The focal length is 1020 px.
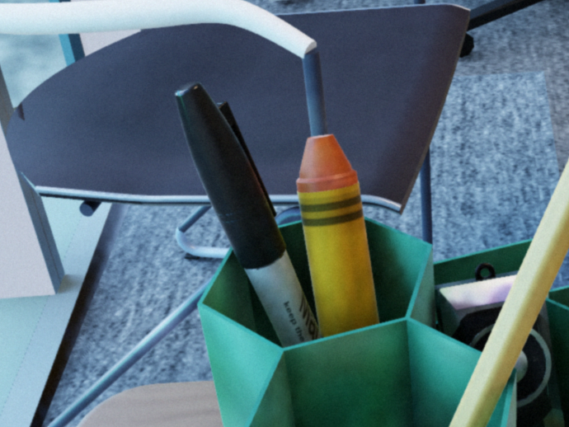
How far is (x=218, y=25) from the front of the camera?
1482 mm

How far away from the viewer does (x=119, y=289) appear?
68.04 inches

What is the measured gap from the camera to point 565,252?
19.8cm

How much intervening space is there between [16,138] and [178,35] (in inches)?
12.66

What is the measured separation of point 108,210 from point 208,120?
171.2cm

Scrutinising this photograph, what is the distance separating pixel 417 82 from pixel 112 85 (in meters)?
0.41

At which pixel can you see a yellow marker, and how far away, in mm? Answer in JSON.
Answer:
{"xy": [322, 210], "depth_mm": 256}

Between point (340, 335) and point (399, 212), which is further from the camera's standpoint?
point (399, 212)

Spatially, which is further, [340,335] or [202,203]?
[202,203]

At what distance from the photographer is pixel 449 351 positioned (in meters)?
0.22

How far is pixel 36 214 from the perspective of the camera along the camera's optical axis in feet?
5.43

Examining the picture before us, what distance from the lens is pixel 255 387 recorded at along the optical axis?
0.24 m

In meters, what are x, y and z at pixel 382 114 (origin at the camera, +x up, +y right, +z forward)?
(0.113, 0.112, 1.181)

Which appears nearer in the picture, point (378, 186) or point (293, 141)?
point (378, 186)

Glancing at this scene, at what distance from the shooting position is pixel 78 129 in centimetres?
127.0

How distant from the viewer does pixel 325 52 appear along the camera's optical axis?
1361 millimetres

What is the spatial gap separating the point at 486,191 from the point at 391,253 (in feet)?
5.28

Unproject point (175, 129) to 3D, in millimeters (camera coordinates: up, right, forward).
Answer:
(102, -132, 1243)
